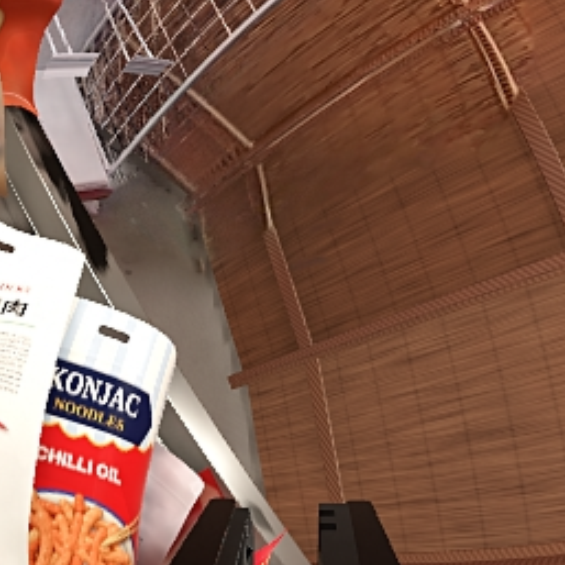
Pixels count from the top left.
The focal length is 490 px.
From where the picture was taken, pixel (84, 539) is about 24 cm away.
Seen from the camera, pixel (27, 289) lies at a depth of 29 cm.
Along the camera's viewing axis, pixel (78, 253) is 34 cm out.
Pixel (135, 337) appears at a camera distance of 33 cm.
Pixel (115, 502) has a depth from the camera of 27 cm.
